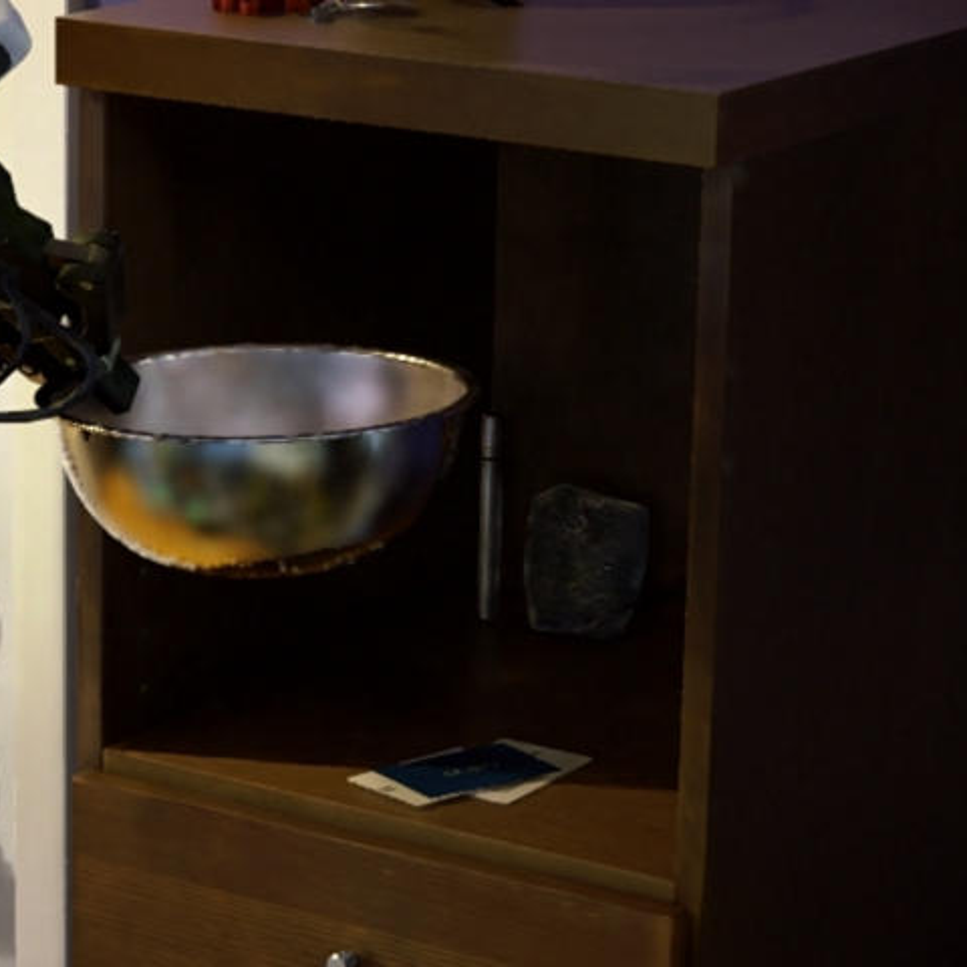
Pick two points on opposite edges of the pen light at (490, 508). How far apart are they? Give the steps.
Actual span ≈ 12.2 cm
Edge pixels: (488, 618), (493, 411)
Apparent span = √((493 − 488)² + (618 − 411)²) = 207 px
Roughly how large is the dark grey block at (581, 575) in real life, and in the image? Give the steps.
Actual span ≈ 8.2 cm
Edge pixels: (574, 634), (593, 491)
Apparent span = √((593 − 574)² + (634 − 491)²) = 144 px
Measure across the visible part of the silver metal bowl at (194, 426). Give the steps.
Actual span ≈ 16.8 cm
Edge pixels: (62, 460), (453, 460)
Apparent span = 453 − 62 = 391 px
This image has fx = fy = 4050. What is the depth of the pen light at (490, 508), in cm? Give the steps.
Distance = focal length × actual span / apparent span = 4050 × 12.2 / 207 = 238.7 cm
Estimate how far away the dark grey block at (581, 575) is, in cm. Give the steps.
Distance = focal length × actual span / apparent span = 4050 × 8.2 / 144 = 230.6 cm
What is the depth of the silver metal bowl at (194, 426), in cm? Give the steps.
Distance = focal length × actual span / apparent span = 4050 × 16.8 / 391 = 174.0 cm
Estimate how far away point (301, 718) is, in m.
2.139
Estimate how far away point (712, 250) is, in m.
1.828
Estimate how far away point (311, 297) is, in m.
2.184
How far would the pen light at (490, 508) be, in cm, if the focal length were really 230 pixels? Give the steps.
Distance = focal length × actual span / apparent span = 230 × 12.2 / 207 = 13.6 cm
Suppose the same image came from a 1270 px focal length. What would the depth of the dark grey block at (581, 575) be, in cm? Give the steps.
Distance = focal length × actual span / apparent span = 1270 × 8.2 / 144 = 72.3 cm
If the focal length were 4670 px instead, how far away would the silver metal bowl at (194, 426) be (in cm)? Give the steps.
Distance = focal length × actual span / apparent span = 4670 × 16.8 / 391 = 200.7 cm
